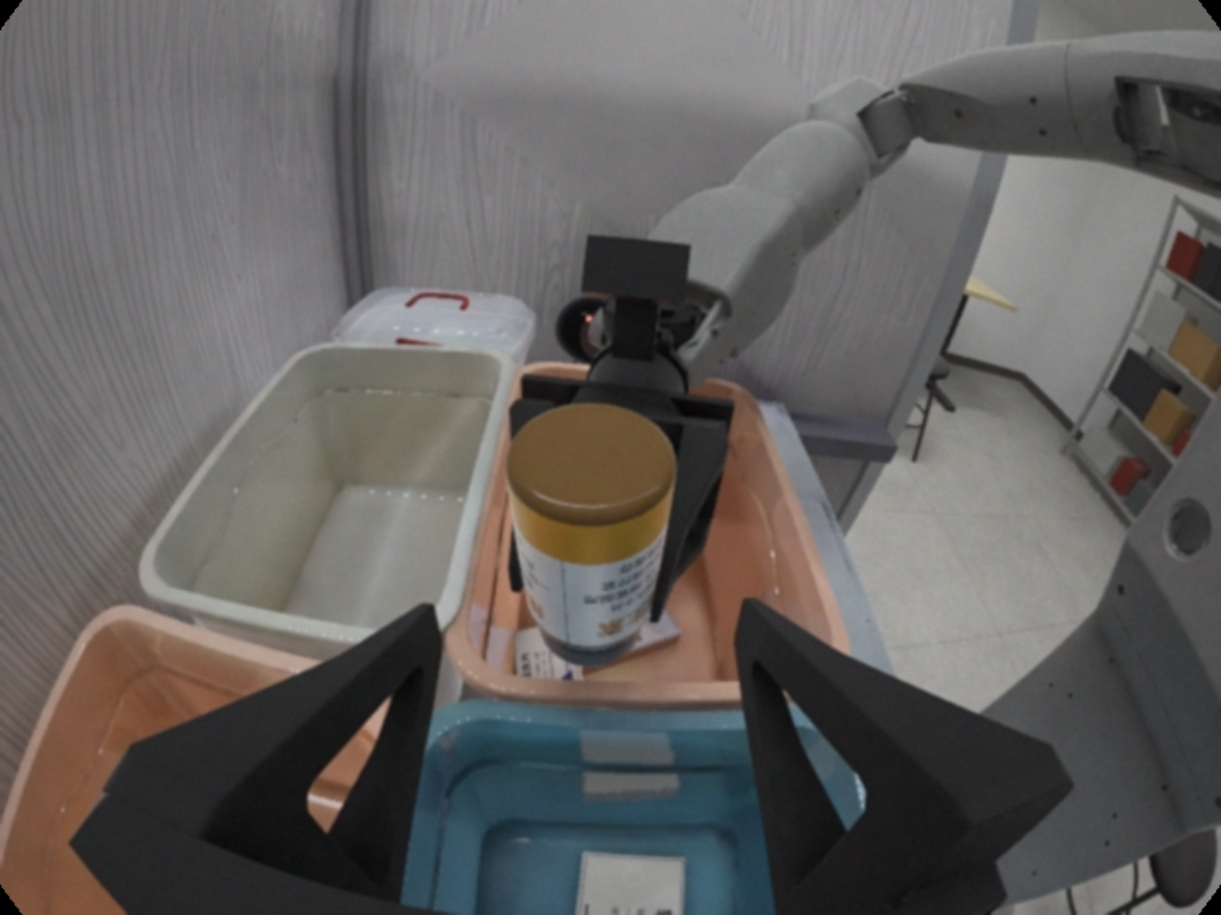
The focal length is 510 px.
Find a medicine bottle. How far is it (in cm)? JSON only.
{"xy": [585, 498], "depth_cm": 13.4}
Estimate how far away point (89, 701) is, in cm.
16.8
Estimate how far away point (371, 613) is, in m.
0.42
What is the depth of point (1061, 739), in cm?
22.9
